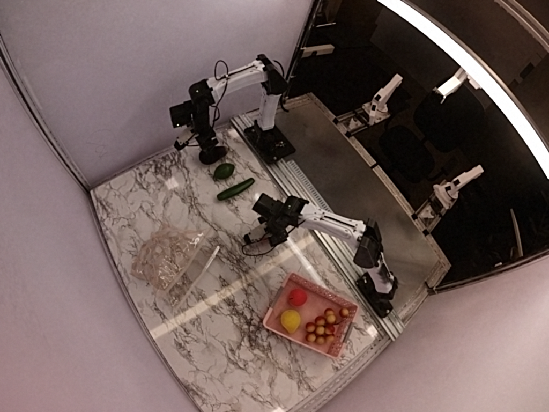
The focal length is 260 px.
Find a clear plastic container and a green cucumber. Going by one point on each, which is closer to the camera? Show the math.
Clear plastic container: pixel (162, 269), depth ≈ 66.2 cm
Green cucumber: pixel (223, 195), depth ≈ 96.4 cm
Compare the depths: 66.2 < 96.4
Closer to the camera: clear plastic container
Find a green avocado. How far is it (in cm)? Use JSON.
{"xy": [222, 174], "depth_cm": 98.5}
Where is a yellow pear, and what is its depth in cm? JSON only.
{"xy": [287, 321], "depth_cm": 79.5}
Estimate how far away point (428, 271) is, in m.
1.064
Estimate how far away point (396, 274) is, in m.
1.021
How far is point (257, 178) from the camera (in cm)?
106.8
